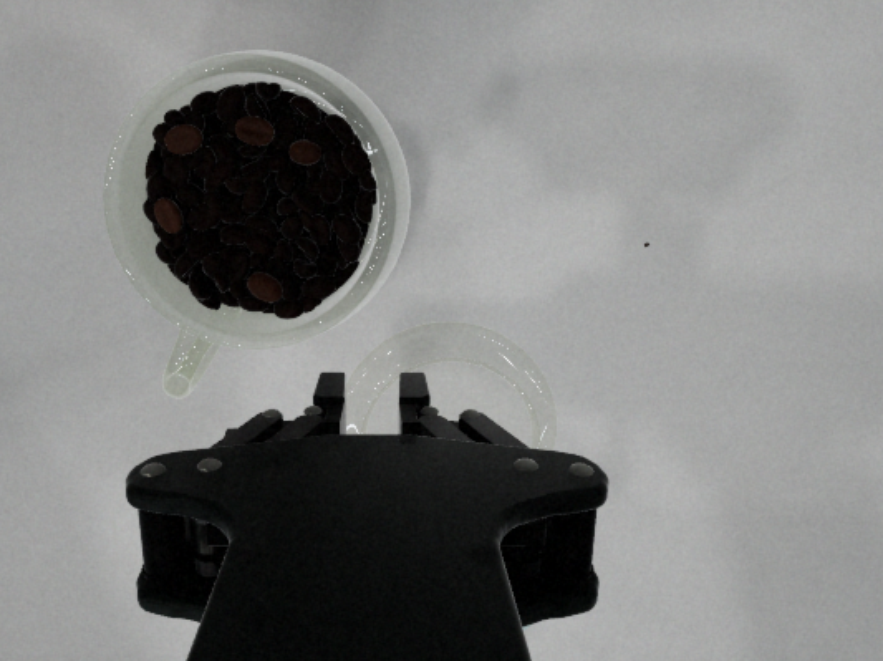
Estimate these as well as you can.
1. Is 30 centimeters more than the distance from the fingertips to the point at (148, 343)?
Yep
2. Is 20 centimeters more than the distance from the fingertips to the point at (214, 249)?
Yep
